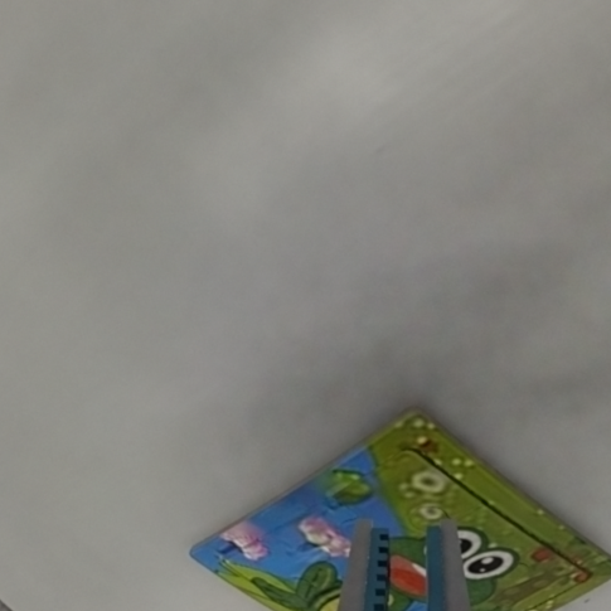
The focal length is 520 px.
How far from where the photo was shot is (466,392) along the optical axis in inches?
6.86

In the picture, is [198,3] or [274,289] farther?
[274,289]

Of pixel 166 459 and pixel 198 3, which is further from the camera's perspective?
pixel 166 459

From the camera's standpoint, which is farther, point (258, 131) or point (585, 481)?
point (585, 481)

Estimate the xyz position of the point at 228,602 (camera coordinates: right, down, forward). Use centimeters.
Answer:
(-5.0, 16.8, 26.0)

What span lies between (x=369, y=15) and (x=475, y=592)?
0.806ft

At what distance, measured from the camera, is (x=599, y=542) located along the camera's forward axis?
19.6 cm

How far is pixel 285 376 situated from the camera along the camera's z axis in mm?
186

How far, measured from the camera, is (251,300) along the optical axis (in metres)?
0.177

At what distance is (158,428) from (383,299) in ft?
0.375

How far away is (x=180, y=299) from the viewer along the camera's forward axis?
0.183 metres

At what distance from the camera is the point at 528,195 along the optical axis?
143 millimetres

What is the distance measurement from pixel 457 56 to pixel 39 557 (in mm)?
373

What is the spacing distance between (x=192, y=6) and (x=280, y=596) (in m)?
0.260

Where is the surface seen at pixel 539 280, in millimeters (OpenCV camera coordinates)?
(74, -6, 153)

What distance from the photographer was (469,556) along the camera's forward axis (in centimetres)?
20.3

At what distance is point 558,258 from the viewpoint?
0.149 meters
